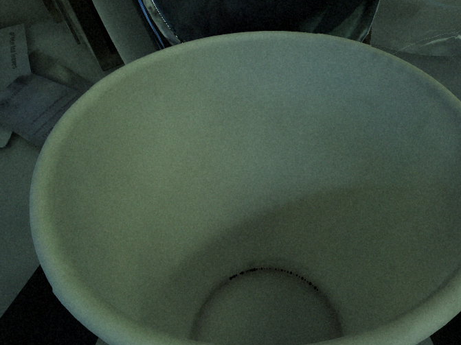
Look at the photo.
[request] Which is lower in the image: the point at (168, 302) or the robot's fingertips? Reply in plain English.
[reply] The point at (168, 302) is lower in the image.
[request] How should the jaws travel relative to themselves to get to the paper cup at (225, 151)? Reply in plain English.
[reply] It's 1.3 cm to the left, 0.7 cm up and 3.4 cm forward.
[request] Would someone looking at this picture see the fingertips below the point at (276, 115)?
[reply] Yes.
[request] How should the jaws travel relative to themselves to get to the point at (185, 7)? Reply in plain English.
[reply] It's 3.4 cm to the left, 4.5 cm up and 9.5 cm forward.
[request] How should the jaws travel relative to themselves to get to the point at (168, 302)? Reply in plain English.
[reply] It's 3.2 cm to the left, 3.7 cm down and 0.9 cm forward.
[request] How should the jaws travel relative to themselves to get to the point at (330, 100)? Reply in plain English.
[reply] It's 1.9 cm to the right, 2.7 cm up and 2.9 cm forward.
